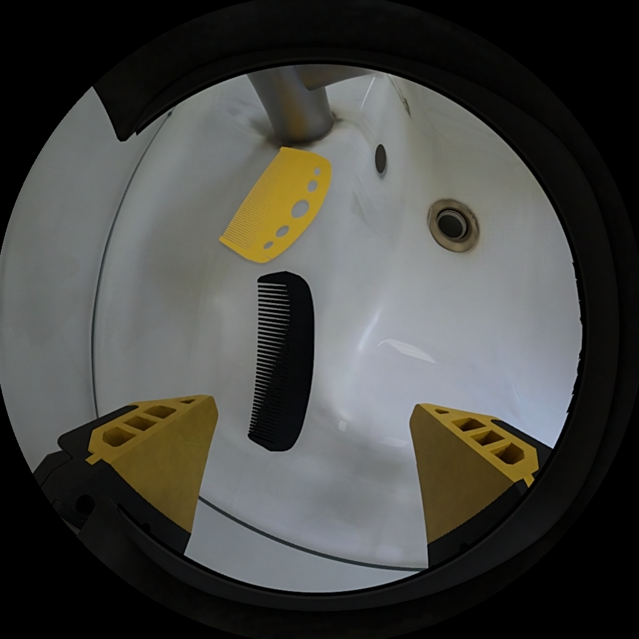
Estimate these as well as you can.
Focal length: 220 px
**Question:** From the jaws, how far left or right is the brass sink drain @ (x=468, y=239), in mm?
**Answer:** right 178

**Question:** How distant is the black comb @ (x=287, y=425) from the gripper fingertips, in mm? Digits only.
**Answer:** 49

**Question:** Tell me the horizontal and vertical moves to align the end effector with the yellow comb @ (x=298, y=164). I need it in mm.
**Answer:** left 12, then up 122

**Question:** Sideways move to line up with the surface at (x=382, y=83), please. I need it in mm.
**Answer:** right 63

**Question:** If the end effector travels 280 mm straight along where it's pointed, does it stop short of the brass sink drain @ (x=468, y=239)?
**Answer:** no

